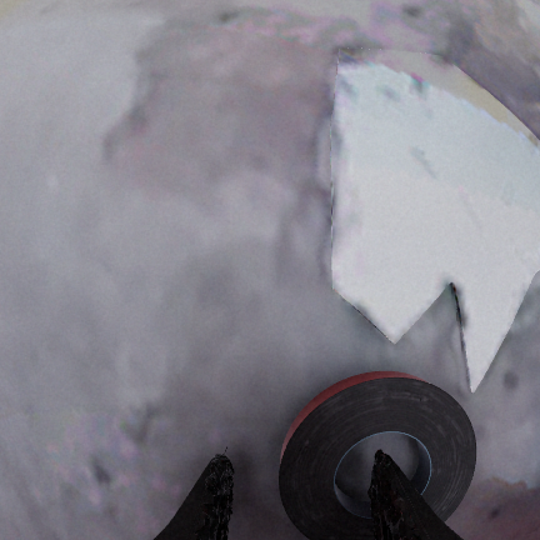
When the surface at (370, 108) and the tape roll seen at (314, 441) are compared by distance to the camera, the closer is the tape roll seen at (314, 441).
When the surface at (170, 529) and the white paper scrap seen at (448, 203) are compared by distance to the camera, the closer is the surface at (170, 529).
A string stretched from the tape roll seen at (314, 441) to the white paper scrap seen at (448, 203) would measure 98 mm.
